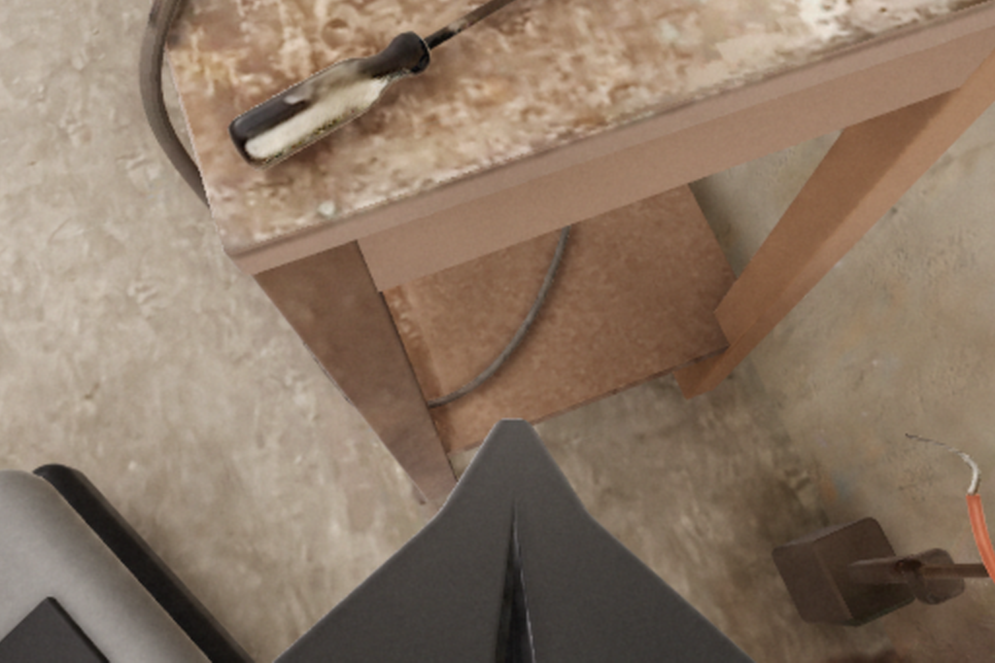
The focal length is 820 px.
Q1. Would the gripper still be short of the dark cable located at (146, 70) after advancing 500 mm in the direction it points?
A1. No

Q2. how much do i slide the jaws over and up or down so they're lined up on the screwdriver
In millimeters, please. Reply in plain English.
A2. For a straight-on approach to the screwdriver, shift the end effector 60 mm to the left and 6 mm up.

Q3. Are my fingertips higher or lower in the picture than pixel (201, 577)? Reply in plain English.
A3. In the picture, the fingertips appear higher than pixel (201, 577).

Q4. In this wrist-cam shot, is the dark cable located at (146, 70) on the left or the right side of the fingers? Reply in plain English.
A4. Compared with the jaws, the dark cable located at (146, 70) is off to the left.

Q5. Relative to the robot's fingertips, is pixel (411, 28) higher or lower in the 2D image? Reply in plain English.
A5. In the 2D image, pixel (411, 28) appears higher than the robot's fingertips.

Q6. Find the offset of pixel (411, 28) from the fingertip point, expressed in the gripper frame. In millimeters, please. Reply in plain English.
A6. In the end effector's own frame, reaching pixel (411, 28) takes a move of 35 mm to the left, 18 mm up and 201 mm forward.

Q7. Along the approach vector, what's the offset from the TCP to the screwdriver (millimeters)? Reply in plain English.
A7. The gripper's remaining advance to be level with the screwdriver is 160 mm.

